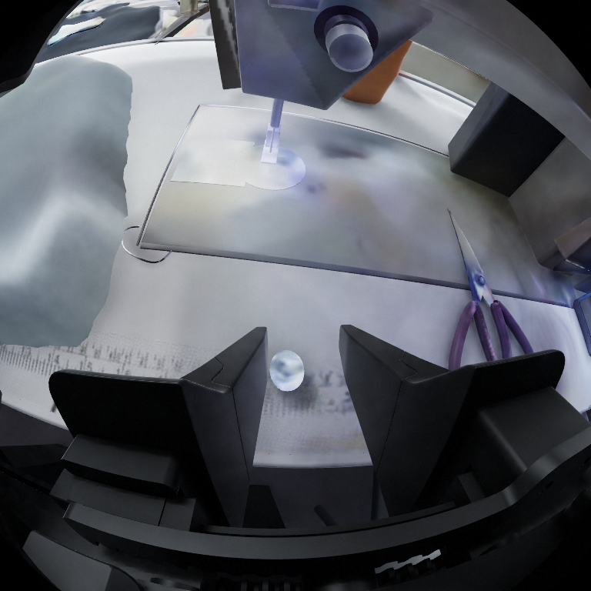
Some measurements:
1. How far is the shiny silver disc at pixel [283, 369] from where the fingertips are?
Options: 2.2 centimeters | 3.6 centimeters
3.6 centimeters
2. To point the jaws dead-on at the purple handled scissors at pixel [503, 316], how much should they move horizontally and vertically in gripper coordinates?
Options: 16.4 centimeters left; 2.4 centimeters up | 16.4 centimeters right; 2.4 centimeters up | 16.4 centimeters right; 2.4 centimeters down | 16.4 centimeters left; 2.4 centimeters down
16.4 centimeters right; 2.4 centimeters down
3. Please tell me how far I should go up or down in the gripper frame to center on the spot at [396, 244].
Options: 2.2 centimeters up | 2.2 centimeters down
2.2 centimeters up
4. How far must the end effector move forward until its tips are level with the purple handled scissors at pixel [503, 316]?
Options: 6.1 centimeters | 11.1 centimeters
6.1 centimeters
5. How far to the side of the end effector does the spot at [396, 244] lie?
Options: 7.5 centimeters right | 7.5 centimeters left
7.5 centimeters right
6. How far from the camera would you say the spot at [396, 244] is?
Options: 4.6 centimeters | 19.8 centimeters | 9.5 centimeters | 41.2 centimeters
19.8 centimeters
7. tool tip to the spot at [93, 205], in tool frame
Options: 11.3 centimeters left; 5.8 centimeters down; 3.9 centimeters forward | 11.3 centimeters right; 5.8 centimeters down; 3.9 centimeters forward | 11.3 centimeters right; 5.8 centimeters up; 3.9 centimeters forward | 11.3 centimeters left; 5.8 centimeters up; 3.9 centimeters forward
11.3 centimeters left; 5.8 centimeters up; 3.9 centimeters forward
